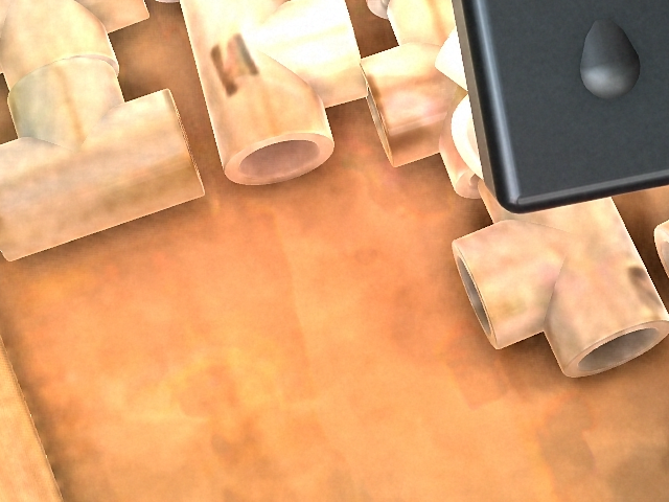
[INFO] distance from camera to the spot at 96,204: 600 millimetres
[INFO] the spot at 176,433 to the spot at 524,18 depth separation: 276 millimetres
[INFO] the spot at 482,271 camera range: 575 millimetres
